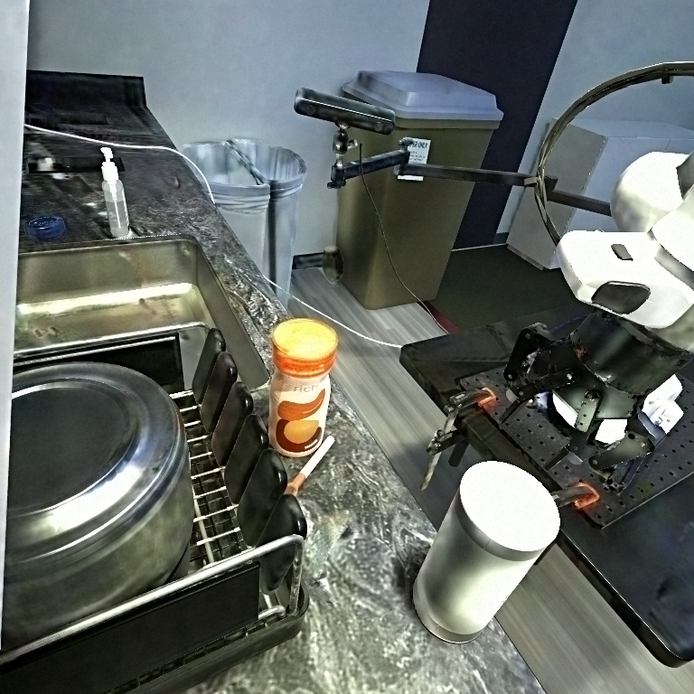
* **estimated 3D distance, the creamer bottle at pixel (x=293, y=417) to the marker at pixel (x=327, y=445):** 8.5 cm.
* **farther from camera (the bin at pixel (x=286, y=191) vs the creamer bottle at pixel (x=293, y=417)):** The bin.
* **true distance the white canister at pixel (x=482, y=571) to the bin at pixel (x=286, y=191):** 164.2 cm.
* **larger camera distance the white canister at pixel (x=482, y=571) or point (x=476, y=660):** Point (x=476, y=660).
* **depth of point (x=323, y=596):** 45.8 cm.
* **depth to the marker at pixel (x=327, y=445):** 59.6 cm.
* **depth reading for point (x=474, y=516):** 34.9 cm.
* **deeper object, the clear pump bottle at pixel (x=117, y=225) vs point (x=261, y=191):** Point (x=261, y=191).
